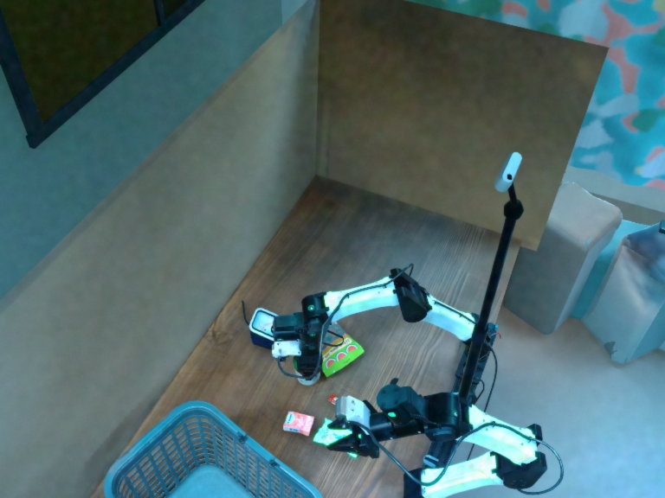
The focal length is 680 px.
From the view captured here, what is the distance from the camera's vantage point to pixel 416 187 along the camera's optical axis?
2398 millimetres

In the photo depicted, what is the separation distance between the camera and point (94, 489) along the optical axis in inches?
68.60

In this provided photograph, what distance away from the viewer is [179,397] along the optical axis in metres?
1.920

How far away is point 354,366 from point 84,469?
30.49 inches

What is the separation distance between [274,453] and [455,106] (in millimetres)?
1146

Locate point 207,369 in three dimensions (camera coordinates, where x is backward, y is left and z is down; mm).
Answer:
(-1984, 363, 350)

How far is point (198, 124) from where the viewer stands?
5.236 feet

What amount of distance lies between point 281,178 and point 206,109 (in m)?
0.665

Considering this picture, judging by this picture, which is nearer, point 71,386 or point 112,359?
point 71,386

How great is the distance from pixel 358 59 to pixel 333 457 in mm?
1187

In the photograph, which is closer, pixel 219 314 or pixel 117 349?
pixel 117 349

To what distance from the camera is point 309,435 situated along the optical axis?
185.0cm

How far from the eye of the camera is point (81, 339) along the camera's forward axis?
1.439 metres

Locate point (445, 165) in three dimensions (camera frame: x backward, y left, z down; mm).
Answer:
(-2272, -376, -278)

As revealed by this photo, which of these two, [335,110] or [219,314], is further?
[335,110]

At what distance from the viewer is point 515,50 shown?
1875 mm

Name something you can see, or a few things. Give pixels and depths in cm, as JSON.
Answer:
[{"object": "plastic basket", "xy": [213, 480], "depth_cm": 173.2}]

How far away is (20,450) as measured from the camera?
53.80 inches
